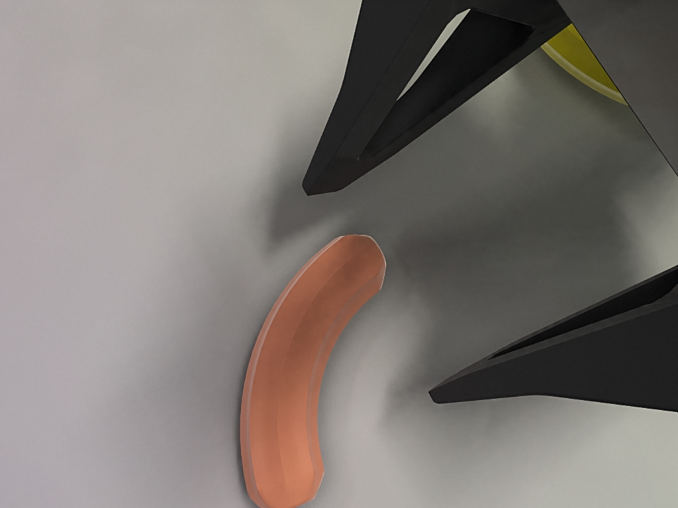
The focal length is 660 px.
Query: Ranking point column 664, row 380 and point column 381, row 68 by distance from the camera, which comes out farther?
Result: point column 381, row 68
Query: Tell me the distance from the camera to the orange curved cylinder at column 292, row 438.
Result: 6.3 inches
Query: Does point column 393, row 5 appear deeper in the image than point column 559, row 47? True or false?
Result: false
